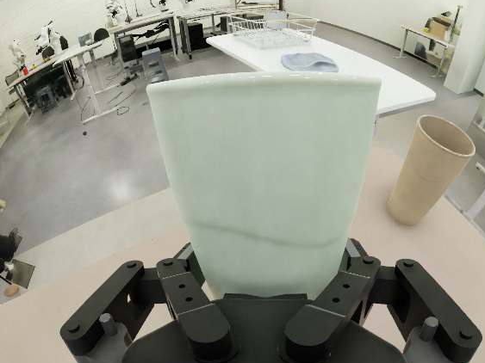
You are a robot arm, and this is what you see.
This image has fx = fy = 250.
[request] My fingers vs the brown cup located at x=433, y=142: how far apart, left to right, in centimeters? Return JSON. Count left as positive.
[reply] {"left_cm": -18.1}
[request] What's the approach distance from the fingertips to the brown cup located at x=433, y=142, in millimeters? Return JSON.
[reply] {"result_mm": 110}
